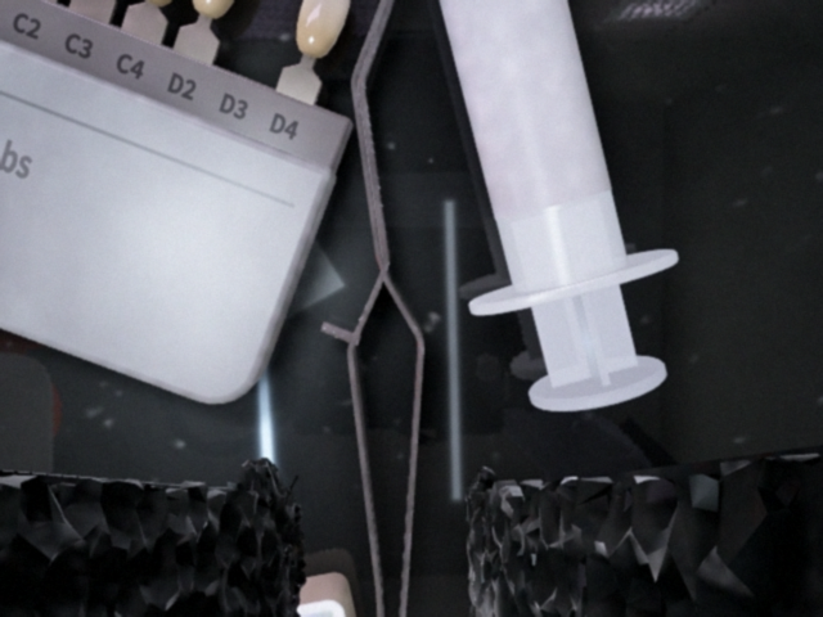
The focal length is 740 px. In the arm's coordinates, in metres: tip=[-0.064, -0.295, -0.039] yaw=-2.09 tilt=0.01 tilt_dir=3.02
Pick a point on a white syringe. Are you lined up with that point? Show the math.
White syringe: pixel (490, 49)
Going straight down, the gripper lands at: (390, 441)
Gap right in the image ≈ 0.015 m
Gap up in the image ≈ 0.063 m
Image right, in the arm's axes = (cos(yaw), sin(yaw)) = (cos(-2.09), sin(-2.09)) = (-0.496, -0.868)
Image up, in the arm's axes = (-sin(yaw), cos(yaw)) = (0.868, -0.496)
Move = gap right × image right + gap up × image up = 0.015 × (-0.496, -0.868) + 0.063 × (0.868, -0.496) = (0.047, -0.044) m
New position = tip + move = (-0.064, -0.295) + (0.047, -0.044) = (-0.017, -0.339) m
Length of the move = √(0.047² + (-0.044)²) = 0.064 m
Lined up (within 0.02 m)? 0.064 ≥ 0.02, so no
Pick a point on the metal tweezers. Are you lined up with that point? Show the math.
Metal tweezers: pixel (370, 55)
Going straight down, the gripper lands at: (390, 441)
Gap right in the image ≈ -0.002 m
Gap up in the image ≈ 0.064 m
Image right, in the arm's axes = (cos(yaw), sin(yaw)) = (cos(-2.09), sin(-2.09)) = (-0.496, -0.868)
Image up, in the arm's axes = (-sin(yaw), cos(yaw)) = (0.868, -0.496)
Move = gap right × image right + gap up × image up = -0.002 × (-0.496, -0.868) + 0.064 × (0.868, -0.496) = (0.057, -0.030) m
New position = tip + move = (-0.064, -0.295) + (0.057, -0.030) = (-0.007, -0.325) m
Length of the move = √(0.057² + (-0.030)²) = 0.064 m
Lined up (within 0.02 m)? 0.064 ≥ 0.02, so no
